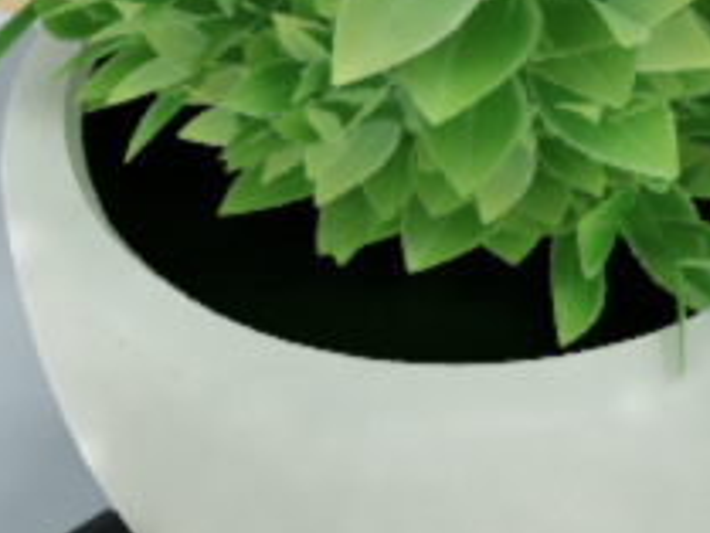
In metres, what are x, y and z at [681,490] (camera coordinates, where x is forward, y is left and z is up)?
(0.073, -0.030, -0.020)

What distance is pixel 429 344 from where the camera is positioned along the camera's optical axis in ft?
0.287

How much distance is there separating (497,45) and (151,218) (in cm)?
6.7

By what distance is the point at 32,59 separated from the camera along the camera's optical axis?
0.109m

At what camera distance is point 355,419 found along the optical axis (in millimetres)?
71

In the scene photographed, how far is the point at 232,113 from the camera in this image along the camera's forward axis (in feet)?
0.273

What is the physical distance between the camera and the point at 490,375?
7.1 cm

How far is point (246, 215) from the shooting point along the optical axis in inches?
4.06

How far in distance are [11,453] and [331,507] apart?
17.2cm

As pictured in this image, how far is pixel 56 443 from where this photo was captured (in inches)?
8.92

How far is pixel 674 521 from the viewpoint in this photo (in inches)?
2.94

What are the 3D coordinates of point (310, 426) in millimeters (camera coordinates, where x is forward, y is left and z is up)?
(73, 3, -13)
